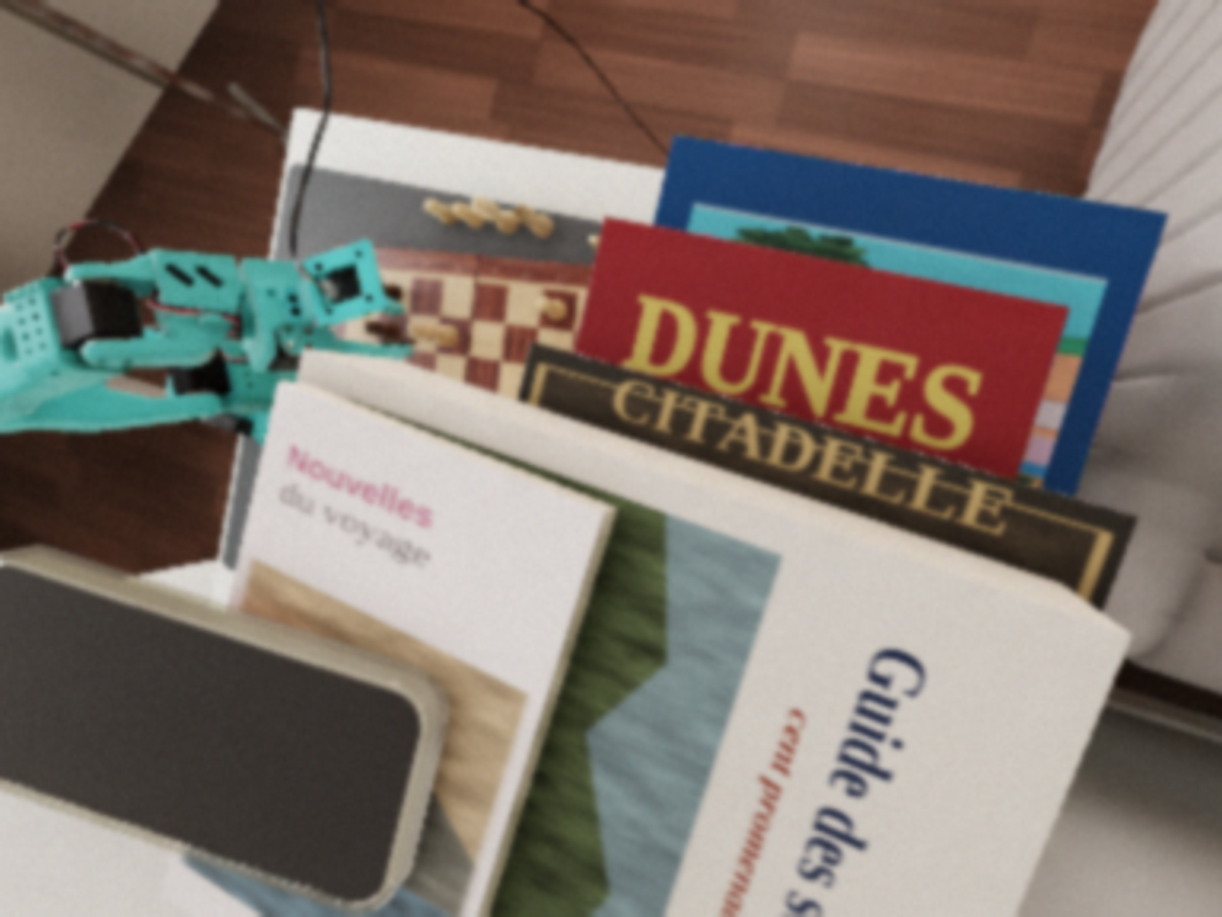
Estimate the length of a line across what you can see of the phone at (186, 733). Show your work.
True size ≈ 7.2 cm
Edge pixels: (151, 843), (228, 605)
Size in pixels = √((228 - 151)² + (843 - 605)²) = 250 px
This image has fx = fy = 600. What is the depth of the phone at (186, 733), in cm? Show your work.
Depth = focal length · true size / size in pixels = 600 · 7.2 / 250 = 17.3 cm
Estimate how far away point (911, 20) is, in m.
1.11
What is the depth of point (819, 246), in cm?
30.2
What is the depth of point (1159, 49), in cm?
69.3
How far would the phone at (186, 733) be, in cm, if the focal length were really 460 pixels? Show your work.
Depth = focal length · true size / size in pixels = 460 · 7.2 / 250 = 13.2 cm
